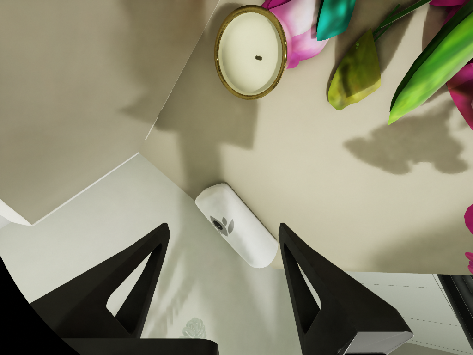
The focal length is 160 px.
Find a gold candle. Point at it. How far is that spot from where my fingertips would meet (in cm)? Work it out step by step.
Where the fingertips would meet: pixel (224, 228), depth ≈ 13.1 cm
Gold candle: pixel (251, 61), depth ≈ 11.9 cm
Ahead = object depth − fingertip depth = 11.9 − 13.1 = -1.2 cm
Right of the fingertips ≈ 2.1 cm
Down from the fingertips ≈ -12.6 cm
Straight-line distance = √(ahead² + right² + down²) = √((-1.2)² + 2.1² + (-12.6)²) = 12.8 cm
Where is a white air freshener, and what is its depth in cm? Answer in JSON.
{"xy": [231, 208], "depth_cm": 28.8}
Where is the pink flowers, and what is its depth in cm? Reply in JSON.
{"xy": [456, 53], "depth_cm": 7.9}
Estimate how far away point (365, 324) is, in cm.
5.2
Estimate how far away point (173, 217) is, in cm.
34.0
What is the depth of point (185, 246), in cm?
33.4
